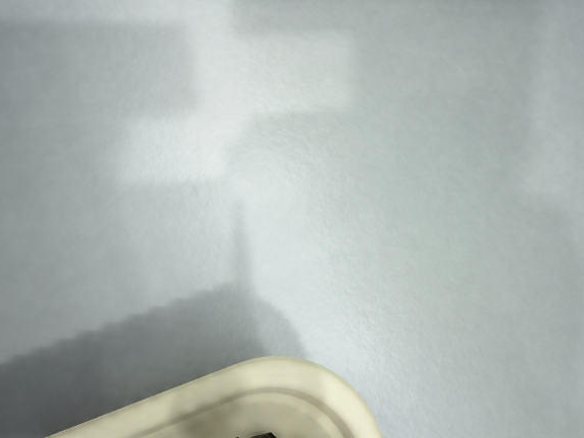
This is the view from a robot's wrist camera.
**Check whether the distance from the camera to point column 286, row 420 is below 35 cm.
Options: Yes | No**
Yes

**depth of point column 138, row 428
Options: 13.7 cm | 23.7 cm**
13.7 cm

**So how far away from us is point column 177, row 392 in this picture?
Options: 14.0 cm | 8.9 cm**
14.0 cm

